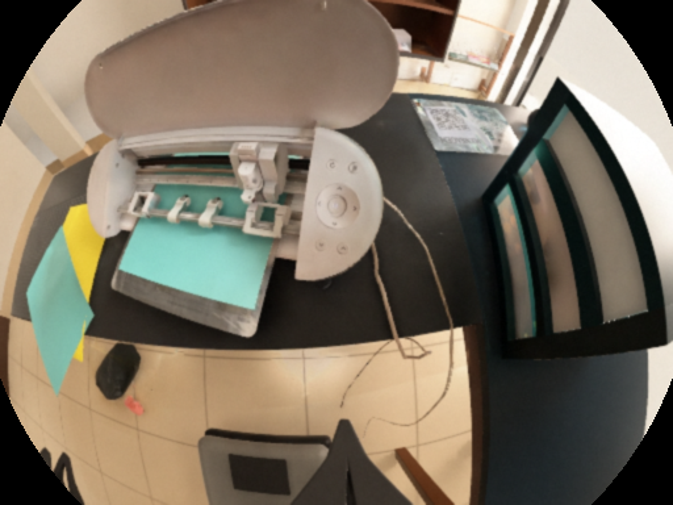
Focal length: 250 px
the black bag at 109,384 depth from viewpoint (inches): 29.2
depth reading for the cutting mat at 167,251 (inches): 9.7
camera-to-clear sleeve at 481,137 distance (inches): 14.5
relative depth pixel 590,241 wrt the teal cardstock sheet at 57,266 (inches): -5.4
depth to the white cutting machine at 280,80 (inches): 7.3
